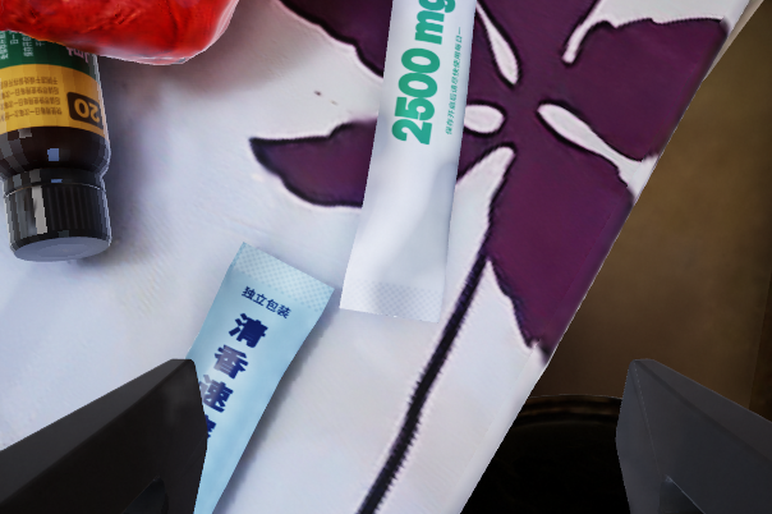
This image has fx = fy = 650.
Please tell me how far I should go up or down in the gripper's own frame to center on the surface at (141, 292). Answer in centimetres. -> 2.4 centimetres down.
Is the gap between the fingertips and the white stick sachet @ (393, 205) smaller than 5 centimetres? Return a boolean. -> False
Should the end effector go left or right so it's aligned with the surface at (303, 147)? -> Left.
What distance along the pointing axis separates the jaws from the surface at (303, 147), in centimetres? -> 8.6 centimetres.
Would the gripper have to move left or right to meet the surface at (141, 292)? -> Left.
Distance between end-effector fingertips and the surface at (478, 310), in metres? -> 0.069 metres.
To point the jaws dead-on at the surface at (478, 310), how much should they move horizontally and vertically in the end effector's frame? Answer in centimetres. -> 1.6 centimetres right, then 2.7 centimetres down.
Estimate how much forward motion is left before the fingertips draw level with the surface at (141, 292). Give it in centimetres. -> 6.4 centimetres.
